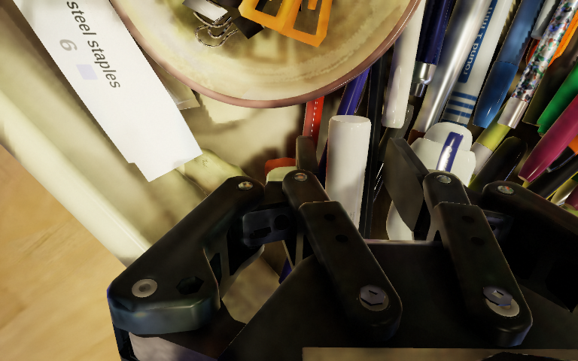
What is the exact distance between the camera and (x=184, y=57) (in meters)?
0.148

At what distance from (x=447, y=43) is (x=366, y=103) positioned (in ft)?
0.143

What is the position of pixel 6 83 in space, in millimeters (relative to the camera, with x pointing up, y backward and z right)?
(31, -115, -89)

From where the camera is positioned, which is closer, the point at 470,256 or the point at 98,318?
the point at 470,256

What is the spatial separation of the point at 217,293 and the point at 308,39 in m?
0.102

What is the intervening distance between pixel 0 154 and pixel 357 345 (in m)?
1.444

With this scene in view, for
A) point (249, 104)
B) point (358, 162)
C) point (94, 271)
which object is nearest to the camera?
point (249, 104)

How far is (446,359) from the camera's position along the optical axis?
2.64 inches

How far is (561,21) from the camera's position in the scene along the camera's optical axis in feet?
0.487

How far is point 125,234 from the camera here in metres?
0.122

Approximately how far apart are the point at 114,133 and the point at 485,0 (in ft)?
0.534

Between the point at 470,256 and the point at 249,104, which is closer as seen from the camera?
the point at 470,256

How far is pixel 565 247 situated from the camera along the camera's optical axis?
10.3 centimetres

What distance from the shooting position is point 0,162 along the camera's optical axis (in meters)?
1.174

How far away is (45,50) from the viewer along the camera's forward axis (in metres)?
0.147

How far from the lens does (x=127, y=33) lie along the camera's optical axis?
13.3cm

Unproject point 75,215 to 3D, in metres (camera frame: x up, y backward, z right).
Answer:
(-0.011, -0.120, -0.070)
